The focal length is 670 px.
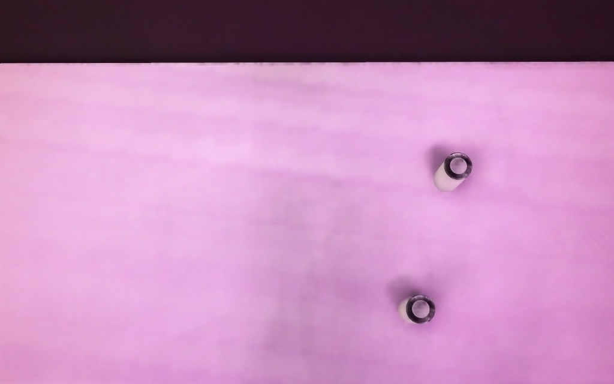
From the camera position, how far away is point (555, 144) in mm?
203

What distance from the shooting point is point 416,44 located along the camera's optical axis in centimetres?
21.6

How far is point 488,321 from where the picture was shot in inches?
7.62

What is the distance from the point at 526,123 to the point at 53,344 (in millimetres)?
155

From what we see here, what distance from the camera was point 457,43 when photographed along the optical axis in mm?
216

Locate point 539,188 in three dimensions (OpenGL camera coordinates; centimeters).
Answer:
(7.0, 0.1, -20.1)

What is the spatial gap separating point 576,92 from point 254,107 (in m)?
0.099

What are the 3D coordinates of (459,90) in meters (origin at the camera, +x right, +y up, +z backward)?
(0.047, 0.031, -0.207)

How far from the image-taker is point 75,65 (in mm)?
211

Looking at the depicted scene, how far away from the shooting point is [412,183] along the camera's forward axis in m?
0.202

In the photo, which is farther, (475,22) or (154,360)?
(475,22)

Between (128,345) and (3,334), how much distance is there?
3.7cm

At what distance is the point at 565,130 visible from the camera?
0.204 m

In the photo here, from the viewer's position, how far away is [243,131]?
206 millimetres

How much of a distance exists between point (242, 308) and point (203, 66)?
7.6 centimetres

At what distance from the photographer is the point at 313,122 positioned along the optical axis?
20.6 centimetres

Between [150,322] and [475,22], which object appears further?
[475,22]

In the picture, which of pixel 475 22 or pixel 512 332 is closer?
pixel 512 332

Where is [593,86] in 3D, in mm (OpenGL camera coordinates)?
(88, 32, -206)

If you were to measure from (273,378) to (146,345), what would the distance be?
0.038 m

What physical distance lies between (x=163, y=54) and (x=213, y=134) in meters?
0.034
